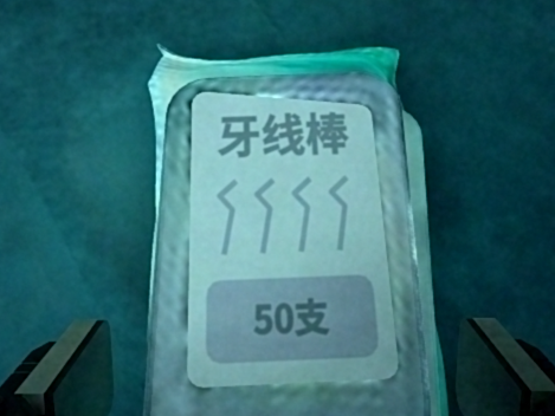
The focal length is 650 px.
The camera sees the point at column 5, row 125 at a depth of 243 millimeters.
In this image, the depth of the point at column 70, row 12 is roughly 264 millimeters.
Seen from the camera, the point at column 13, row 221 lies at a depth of 228 millimeters.
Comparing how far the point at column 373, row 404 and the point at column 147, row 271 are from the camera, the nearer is the point at column 373, row 404.
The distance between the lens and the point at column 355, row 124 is 164 millimeters.
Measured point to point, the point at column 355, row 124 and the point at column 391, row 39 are 110 millimeters apart.
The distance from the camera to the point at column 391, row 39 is 260 millimeters.
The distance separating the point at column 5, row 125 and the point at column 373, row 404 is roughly 177 millimeters.
